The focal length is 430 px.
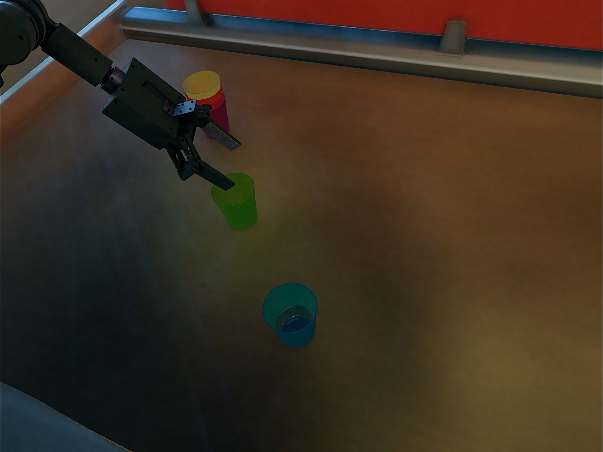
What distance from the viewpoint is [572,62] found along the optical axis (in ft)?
2.95

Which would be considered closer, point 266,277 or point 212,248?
point 266,277

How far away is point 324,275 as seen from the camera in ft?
2.34

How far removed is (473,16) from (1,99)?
3.624 feet

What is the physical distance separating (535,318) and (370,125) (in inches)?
19.72

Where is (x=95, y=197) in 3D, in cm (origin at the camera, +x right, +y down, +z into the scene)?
(-42.6, -5.8, 88.5)

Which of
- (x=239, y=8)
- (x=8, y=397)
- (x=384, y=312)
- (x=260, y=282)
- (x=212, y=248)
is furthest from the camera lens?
(x=239, y=8)

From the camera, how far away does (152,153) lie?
949 millimetres

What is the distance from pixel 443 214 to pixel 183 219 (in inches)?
18.95

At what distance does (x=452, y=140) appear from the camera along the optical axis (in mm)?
867

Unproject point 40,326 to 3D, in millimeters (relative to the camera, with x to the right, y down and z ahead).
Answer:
(-436, 167, 716)

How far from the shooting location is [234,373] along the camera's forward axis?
24.79 inches

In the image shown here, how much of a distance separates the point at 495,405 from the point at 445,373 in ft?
0.23

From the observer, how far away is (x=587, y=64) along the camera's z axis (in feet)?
2.91

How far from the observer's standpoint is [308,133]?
0.93 m

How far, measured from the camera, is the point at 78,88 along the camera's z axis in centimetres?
114.5

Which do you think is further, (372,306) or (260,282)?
(260,282)
